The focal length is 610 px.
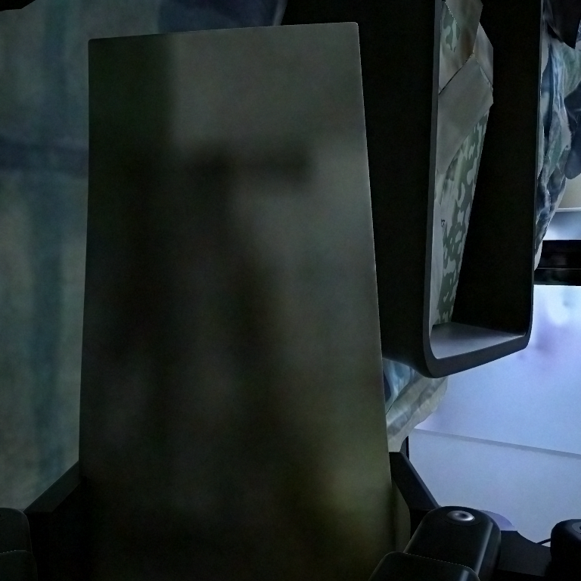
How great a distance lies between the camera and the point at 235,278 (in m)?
0.126

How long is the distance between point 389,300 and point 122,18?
0.568 feet

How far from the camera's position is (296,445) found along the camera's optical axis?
11.9 centimetres

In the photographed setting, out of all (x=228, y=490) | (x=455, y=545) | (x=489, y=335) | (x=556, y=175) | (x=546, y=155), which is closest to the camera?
(x=455, y=545)

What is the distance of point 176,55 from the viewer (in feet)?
0.436

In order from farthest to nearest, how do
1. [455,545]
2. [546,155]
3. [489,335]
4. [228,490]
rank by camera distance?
[546,155]
[489,335]
[228,490]
[455,545]

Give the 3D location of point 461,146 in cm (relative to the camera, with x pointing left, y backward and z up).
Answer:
(-11.9, -42.2, 10.0)

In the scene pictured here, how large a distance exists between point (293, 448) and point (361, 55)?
248 millimetres

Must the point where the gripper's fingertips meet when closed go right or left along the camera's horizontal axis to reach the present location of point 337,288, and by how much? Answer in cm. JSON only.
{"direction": "right", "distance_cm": 2.0}

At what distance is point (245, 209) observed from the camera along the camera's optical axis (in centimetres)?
12.8

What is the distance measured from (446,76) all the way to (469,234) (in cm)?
18.1

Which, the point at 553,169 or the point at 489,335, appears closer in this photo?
the point at 489,335

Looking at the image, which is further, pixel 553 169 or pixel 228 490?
pixel 553 169

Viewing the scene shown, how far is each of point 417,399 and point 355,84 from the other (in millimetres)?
449

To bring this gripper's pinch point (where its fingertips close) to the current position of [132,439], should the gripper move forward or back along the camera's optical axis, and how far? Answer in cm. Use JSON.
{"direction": "back", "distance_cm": 2.2}

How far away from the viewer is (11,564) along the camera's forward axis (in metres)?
0.072

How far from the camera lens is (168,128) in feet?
0.431

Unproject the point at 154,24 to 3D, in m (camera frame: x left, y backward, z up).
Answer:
(0.060, -0.269, 0.118)

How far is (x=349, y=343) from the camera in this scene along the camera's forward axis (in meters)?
0.122

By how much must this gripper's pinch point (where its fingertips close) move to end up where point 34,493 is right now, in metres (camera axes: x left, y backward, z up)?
(0.082, -0.076, -0.027)

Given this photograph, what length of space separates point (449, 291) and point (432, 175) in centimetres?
19.8

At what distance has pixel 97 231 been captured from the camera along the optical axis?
0.425 feet

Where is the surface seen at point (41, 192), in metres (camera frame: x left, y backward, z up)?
(0.091, -0.224, 0.036)

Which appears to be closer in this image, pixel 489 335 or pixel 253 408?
pixel 253 408

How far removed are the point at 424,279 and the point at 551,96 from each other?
2.582 ft

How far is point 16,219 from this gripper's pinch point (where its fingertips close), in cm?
13.3

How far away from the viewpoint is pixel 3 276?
0.211 m
